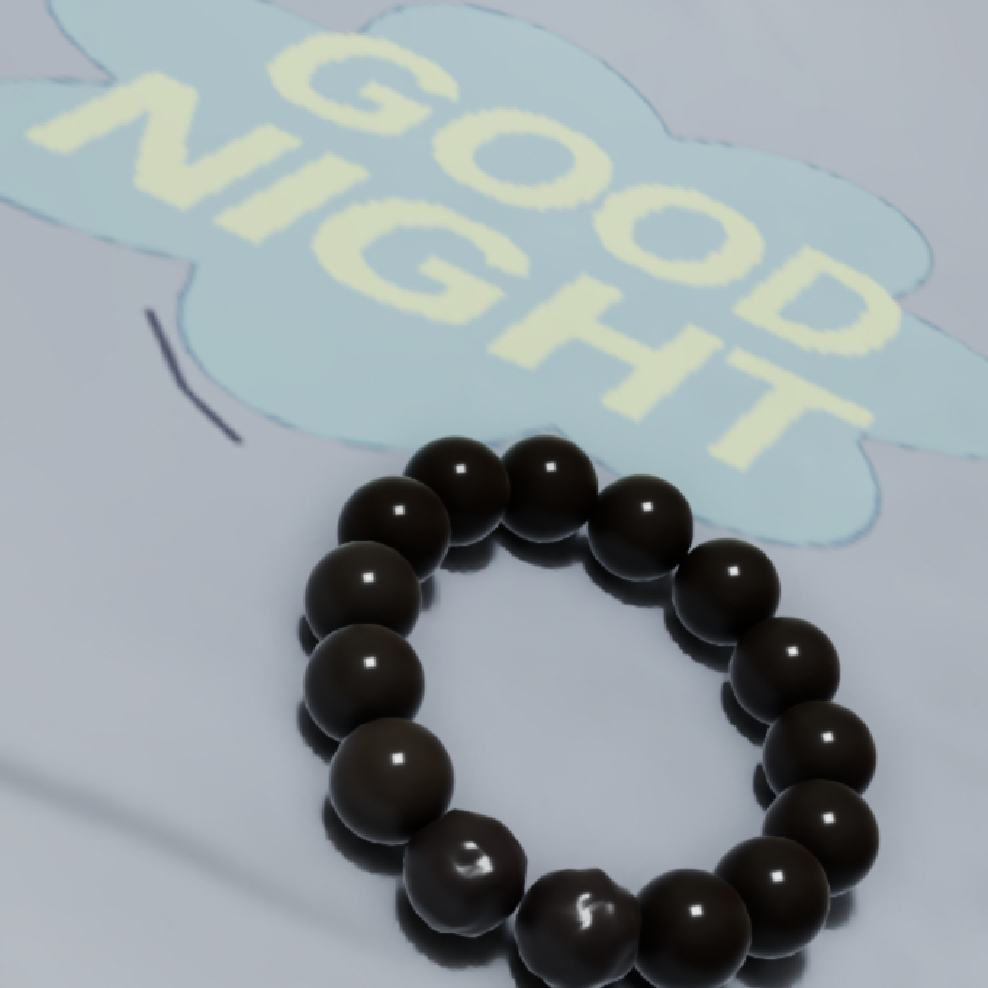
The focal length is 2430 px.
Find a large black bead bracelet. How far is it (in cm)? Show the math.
Position in the image: (766, 887)
Endpoints: (382, 476), (774, 958)
Apparent span = √((774 − 382)² + (958 − 476)²) = 621 px
Physical span ≈ 8.1 cm
Distance from the camera = focal length × physical span / apparent span = 2430 × 8.1 / 621 = 31.7 cm
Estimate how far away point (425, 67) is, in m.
0.431
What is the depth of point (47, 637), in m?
0.303
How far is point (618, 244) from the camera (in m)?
0.417
